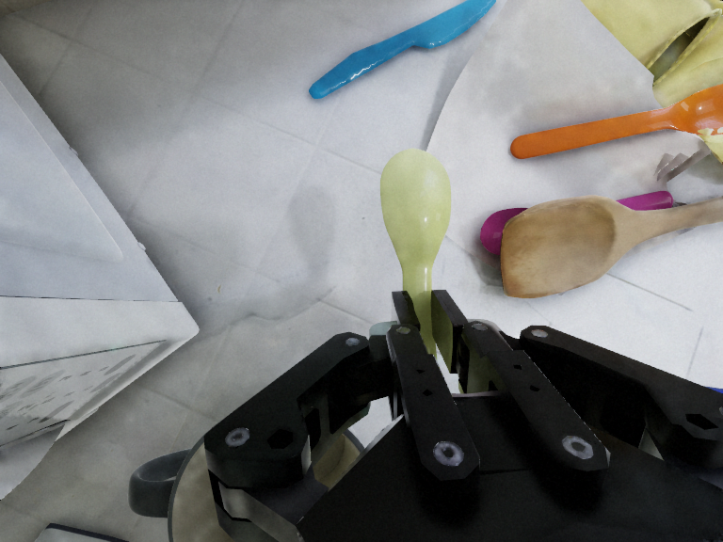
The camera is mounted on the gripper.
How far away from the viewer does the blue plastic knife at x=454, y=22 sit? 292 millimetres, roughly.
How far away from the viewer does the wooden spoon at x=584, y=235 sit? 259 millimetres, roughly.
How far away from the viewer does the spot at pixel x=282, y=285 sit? 271 millimetres, roughly.
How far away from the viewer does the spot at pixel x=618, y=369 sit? 100 millimetres, roughly.
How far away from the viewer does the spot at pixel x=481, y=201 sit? 279 millimetres, roughly.
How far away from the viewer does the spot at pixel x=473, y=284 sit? 274 millimetres, roughly.
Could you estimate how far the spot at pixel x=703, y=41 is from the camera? Estimated at 243 millimetres.
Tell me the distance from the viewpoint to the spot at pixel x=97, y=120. It's about 282 millimetres away.
